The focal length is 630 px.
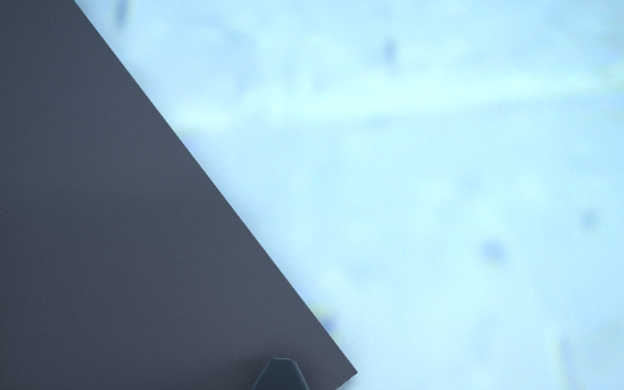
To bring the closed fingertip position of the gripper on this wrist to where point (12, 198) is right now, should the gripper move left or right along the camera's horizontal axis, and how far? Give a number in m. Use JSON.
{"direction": "left", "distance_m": 0.058}

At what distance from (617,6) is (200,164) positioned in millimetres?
122

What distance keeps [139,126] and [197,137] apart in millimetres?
13

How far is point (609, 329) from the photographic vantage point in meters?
0.13

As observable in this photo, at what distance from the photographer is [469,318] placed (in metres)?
0.13

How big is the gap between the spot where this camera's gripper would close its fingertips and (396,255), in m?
0.04

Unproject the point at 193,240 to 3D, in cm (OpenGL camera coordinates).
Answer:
(-2.5, -0.9, -13.1)

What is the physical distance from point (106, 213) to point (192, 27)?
57mm

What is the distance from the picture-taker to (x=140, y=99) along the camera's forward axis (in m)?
0.15

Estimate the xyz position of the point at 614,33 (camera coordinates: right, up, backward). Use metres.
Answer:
(0.081, 0.043, -0.168)

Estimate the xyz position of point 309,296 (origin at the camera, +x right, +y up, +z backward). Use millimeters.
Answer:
(0, -21, -130)

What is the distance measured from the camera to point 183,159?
14.0 cm

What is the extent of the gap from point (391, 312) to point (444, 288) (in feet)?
0.04

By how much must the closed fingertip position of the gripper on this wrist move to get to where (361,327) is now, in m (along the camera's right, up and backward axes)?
(0.016, 0.008, -0.014)

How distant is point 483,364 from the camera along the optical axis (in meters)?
0.12

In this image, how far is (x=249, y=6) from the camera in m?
0.17

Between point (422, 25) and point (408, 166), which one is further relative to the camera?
point (422, 25)

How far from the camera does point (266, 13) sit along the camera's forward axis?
16.6cm

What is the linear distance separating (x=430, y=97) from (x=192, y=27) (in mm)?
63

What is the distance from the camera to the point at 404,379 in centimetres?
12.3

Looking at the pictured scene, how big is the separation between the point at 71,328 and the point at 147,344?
0.01 m

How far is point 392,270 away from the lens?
13.4 cm

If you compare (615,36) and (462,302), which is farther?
(615,36)

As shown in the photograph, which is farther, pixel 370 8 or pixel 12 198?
pixel 370 8
